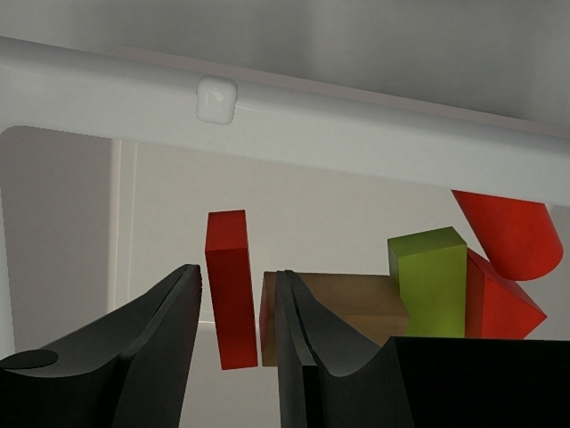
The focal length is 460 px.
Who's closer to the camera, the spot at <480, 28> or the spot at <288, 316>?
The spot at <288, 316>
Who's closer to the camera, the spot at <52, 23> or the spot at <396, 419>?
The spot at <396, 419>
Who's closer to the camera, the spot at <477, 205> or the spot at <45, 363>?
The spot at <45, 363>
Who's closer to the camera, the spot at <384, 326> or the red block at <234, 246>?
The red block at <234, 246>
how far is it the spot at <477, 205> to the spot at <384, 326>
Approx. 2.1 inches
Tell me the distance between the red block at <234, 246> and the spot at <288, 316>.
Approx. 1.7 inches
